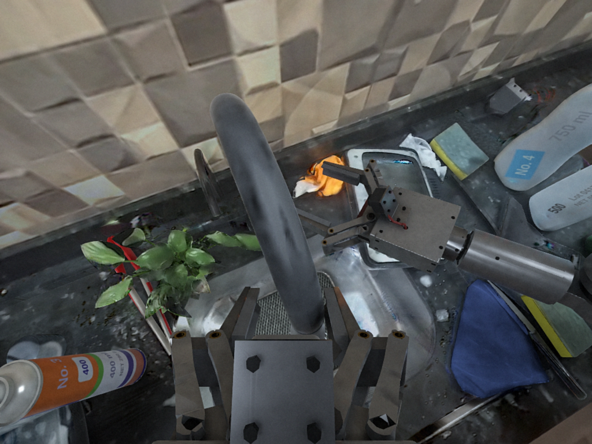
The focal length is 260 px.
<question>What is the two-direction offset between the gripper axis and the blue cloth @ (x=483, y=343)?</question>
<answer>To center the blue cloth @ (x=483, y=343) on the tool axis, the gripper moves 32.7 cm right and 19.2 cm down.</answer>
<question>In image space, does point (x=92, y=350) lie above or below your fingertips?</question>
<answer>Point (x=92, y=350) appears below the fingertips in the frame.</answer>
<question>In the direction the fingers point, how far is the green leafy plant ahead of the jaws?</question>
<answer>The fingertips would come level with the green leafy plant after a forward move of 18.2 cm.</answer>
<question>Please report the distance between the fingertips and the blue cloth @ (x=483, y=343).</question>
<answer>Right now, the blue cloth @ (x=483, y=343) is 43.1 cm from the gripper tips.</answer>
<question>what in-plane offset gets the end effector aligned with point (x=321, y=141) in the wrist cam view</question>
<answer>Before approaching point (x=321, y=141), the arm must first move 5.8 cm right and 16.4 cm up.</answer>
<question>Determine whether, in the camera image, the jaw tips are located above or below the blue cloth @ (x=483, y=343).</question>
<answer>The jaw tips appear above the blue cloth @ (x=483, y=343) in the camera image.</answer>
